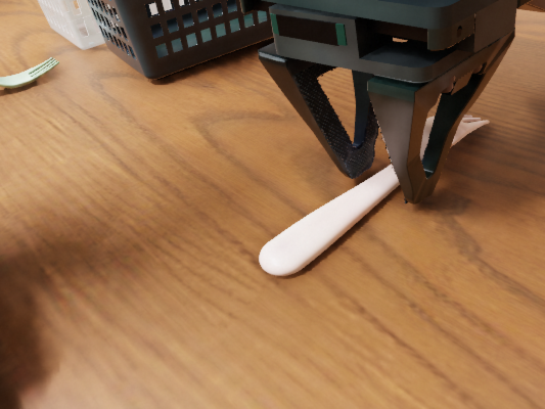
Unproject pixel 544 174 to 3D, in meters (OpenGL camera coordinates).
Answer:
(0.129, 0.014, -0.268)

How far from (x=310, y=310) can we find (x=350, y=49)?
0.323 feet

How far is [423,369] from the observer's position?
191 millimetres

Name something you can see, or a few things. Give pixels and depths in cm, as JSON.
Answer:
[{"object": "pale pink fork", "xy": [318, 223], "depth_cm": 24.9}, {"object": "light green fork", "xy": [16, 78], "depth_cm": 47.0}]

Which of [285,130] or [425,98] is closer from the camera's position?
[425,98]

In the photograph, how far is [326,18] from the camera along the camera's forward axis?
0.661 feet

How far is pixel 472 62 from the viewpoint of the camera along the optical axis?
0.21 meters

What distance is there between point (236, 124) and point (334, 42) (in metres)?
0.16

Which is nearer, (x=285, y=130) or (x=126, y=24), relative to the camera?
(x=285, y=130)

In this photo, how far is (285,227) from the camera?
26.4cm

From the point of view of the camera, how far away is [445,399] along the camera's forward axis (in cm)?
18.1

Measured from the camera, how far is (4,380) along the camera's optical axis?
214mm

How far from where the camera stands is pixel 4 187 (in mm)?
333

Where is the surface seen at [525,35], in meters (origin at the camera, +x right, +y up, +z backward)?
(0.179, 0.120, -0.402)

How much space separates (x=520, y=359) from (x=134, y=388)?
133 millimetres

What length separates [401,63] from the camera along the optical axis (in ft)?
0.63

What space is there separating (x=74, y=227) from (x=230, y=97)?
0.15 metres

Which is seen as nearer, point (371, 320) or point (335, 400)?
point (335, 400)
